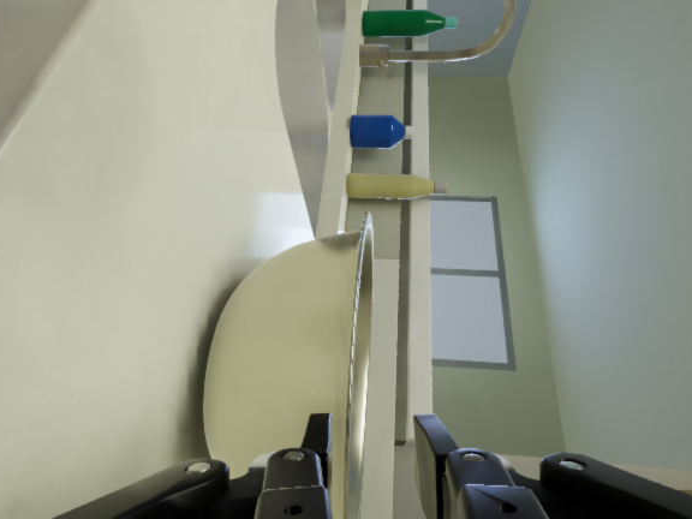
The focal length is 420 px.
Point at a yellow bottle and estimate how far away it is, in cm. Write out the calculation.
Pixel: (362, 186)
Endpoints: (346, 185), (447, 187)
Apparent span = √((447 - 346)² + (187 - 185)²) = 101 px
Physical span ≈ 20.0 cm
Depth = focal length × physical span / apparent span = 420 × 20.0 / 101 = 83.2 cm
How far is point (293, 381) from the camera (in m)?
0.170
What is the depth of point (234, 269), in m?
0.247
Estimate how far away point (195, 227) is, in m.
0.194
